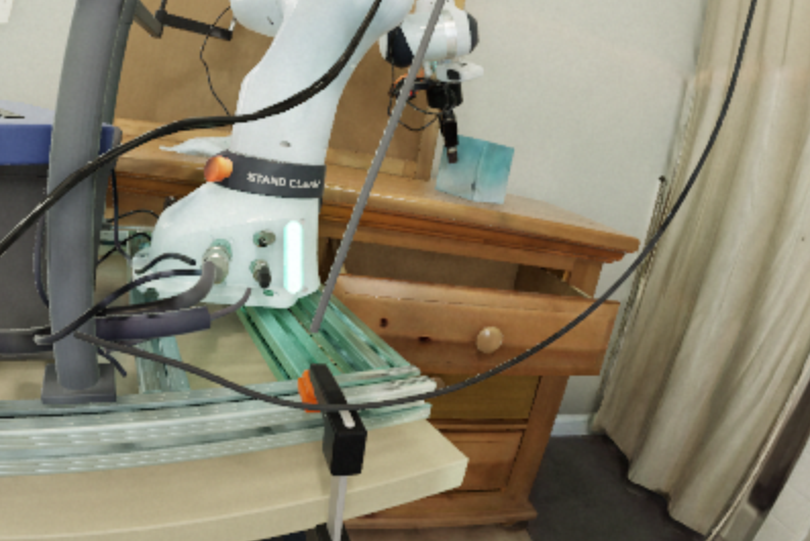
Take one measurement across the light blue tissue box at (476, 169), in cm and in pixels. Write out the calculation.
Real size ≈ 15.0 cm
Opposite edges: (440, 162), (507, 176)
Apparent size = √((507 − 440)² + (176 − 162)²) = 68 px
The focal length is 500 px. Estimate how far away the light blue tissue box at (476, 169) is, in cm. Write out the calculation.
Depth = focal length × real size ÷ apparent size = 500 × 15.0 ÷ 68 = 110.3 cm
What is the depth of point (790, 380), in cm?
105.2
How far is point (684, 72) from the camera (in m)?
1.566
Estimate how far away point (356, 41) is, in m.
0.384
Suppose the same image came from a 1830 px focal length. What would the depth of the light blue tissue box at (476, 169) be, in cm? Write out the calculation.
Depth = focal length × real size ÷ apparent size = 1830 × 15.0 ÷ 68 = 403.7 cm
